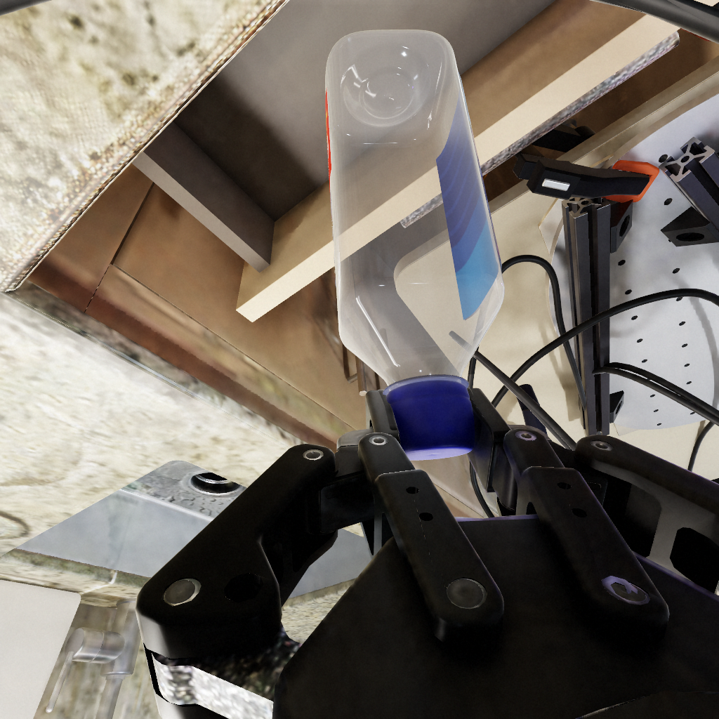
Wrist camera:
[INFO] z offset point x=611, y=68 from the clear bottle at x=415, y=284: 9.7 centimetres
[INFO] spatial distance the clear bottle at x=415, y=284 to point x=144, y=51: 15.9 centimetres
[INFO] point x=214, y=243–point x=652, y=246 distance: 45.8 centimetres
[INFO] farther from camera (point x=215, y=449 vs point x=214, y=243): Point x=214, y=243
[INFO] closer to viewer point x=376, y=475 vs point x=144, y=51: Point x=376, y=475
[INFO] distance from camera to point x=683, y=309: 42.2 centimetres
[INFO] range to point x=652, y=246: 36.4 centimetres
